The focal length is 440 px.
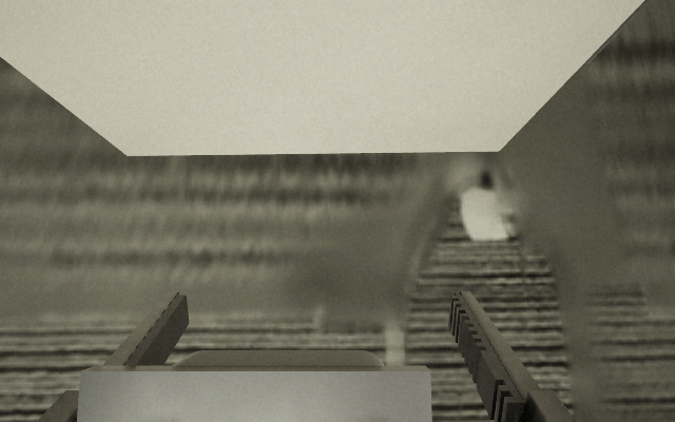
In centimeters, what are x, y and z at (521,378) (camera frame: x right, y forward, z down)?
(4.5, 10.7, 4.1)

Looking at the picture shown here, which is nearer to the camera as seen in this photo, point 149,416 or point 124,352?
point 149,416

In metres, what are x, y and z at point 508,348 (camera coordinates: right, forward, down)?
(0.047, 0.119, 0.038)

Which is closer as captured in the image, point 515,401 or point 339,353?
point 339,353

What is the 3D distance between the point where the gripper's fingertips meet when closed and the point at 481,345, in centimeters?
5.6

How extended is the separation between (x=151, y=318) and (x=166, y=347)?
1.0cm

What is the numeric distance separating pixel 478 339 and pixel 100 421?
0.361 ft

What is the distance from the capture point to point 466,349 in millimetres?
131

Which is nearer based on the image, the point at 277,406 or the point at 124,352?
the point at 277,406

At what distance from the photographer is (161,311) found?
0.453 feet

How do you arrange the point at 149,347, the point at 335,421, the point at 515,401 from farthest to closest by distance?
1. the point at 149,347
2. the point at 515,401
3. the point at 335,421

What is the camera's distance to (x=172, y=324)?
138 millimetres

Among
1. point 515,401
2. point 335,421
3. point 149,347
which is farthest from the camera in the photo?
point 149,347

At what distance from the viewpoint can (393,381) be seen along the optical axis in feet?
0.110

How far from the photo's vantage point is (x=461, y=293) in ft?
0.492

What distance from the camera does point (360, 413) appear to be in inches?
1.30

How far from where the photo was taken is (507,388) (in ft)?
0.340

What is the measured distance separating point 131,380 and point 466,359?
4.57 inches

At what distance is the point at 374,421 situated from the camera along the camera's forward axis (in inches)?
1.30

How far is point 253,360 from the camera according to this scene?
1.77 inches

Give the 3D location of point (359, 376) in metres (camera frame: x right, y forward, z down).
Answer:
(0.002, 0.033, 0.013)

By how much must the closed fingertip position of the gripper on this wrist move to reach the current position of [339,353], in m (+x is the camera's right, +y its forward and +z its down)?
(0.006, -0.104, -0.018)

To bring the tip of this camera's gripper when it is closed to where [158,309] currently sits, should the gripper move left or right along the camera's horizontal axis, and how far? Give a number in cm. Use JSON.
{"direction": "left", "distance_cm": 5.1}

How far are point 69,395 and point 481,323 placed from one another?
0.357 feet
